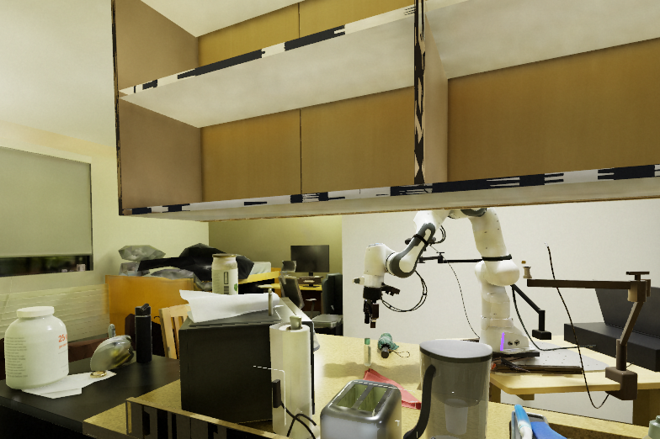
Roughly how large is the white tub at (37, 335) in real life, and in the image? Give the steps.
True span ≈ 30.4 cm
Edges: (33, 307), (38, 387)
Span in pixels = √((38 − 33)² + (387 − 307)²) = 80 px
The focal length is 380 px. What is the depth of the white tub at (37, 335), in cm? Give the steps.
Distance = focal length × true span / span in pixels = 380 × 30.4 / 80 = 144.4 cm
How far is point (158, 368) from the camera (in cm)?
163.7
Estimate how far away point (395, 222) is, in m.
3.282
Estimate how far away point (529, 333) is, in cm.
286.1
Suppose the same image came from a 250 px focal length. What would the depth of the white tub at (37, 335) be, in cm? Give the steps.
Distance = focal length × true span / span in pixels = 250 × 30.4 / 80 = 95.0 cm
